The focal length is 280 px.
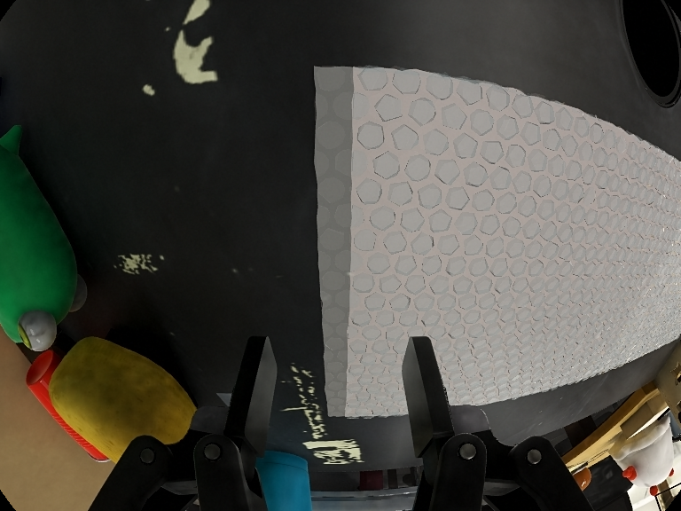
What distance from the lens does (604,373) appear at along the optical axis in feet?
0.65

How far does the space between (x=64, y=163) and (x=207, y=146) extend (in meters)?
0.09

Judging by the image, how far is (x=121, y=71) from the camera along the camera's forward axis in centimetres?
7.5

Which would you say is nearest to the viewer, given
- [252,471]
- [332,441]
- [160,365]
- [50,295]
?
[252,471]

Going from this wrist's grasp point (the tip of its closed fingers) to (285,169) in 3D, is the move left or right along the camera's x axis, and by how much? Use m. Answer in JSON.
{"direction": "left", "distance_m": 0.020}

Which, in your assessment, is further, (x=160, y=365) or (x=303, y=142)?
(x=160, y=365)

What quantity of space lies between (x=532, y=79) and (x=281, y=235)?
0.12 meters

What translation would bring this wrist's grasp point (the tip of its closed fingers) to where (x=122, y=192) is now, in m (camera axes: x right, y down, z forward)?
(-0.101, -0.064, 0.003)

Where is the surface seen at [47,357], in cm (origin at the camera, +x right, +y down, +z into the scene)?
(-25.0, 8.7, 13.8)

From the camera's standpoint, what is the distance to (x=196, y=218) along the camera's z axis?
0.11 metres

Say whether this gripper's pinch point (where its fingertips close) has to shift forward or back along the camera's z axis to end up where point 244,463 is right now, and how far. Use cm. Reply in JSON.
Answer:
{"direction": "back", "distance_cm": 4.0}

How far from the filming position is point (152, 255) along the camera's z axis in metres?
0.12

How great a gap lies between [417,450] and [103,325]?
20.9cm

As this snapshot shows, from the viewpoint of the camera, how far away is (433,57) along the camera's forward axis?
0.08 m

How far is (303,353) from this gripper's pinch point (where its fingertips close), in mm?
60

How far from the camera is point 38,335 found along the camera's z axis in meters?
0.08

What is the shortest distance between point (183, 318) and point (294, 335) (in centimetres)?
6.5

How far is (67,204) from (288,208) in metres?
0.13

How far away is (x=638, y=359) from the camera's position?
197 mm

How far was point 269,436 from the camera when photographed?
21.7 cm

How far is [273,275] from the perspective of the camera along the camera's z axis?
126 millimetres

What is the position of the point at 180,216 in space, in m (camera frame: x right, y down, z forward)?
(-0.070, -0.017, 0.110)

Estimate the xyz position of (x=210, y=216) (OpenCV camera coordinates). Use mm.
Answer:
(-55, -16, 111)

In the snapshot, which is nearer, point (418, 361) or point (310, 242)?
point (418, 361)

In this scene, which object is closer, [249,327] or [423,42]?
[423,42]

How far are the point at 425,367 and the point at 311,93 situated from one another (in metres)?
0.10

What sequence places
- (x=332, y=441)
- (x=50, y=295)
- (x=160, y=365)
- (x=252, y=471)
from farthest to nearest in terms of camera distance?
(x=332, y=441), (x=160, y=365), (x=50, y=295), (x=252, y=471)
